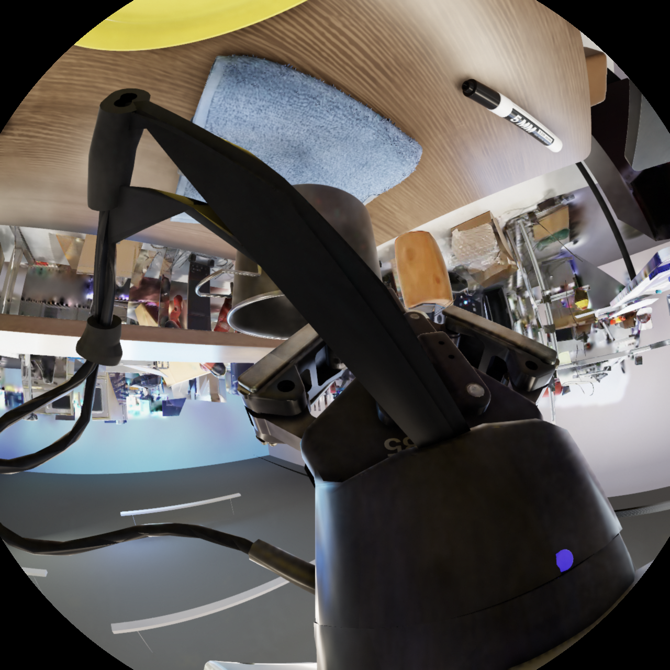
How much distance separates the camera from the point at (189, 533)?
about 6.3 cm
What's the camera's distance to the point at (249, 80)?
about 9.5 cm
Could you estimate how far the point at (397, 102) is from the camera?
about 13.9 cm
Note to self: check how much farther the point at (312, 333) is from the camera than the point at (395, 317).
about 6.8 cm
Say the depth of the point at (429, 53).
about 9.5 cm
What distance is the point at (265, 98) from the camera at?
about 10.9 cm
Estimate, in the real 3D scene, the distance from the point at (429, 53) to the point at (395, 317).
about 19.1 cm
